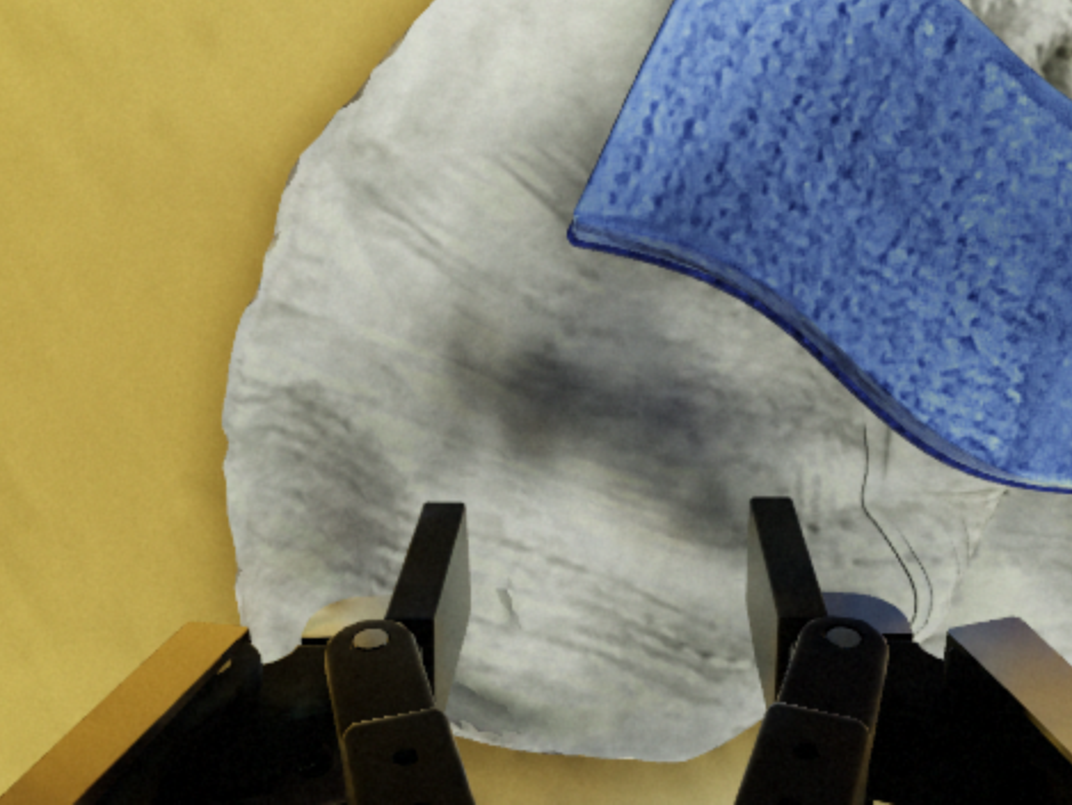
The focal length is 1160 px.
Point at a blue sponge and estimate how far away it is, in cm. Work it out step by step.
Pixel: (904, 216)
Opposite edges: (831, 372), (1013, 52)
Apparent size = √((1013 - 831)² + (372 - 52)²) = 368 px
True size ≈ 6.5 cm
Distance = focal length · true size / apparent size = 1160 · 6.5 / 368 = 20.5 cm
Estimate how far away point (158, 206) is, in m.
0.246
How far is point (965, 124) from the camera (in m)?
0.203
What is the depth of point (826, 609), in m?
0.164
